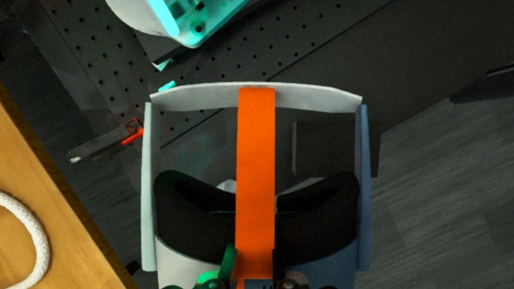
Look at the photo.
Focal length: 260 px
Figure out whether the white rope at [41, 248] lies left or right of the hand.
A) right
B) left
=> B
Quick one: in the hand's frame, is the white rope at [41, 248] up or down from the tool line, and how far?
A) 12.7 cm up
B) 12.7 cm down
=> B
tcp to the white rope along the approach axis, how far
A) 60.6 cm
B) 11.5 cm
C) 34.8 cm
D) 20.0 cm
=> D
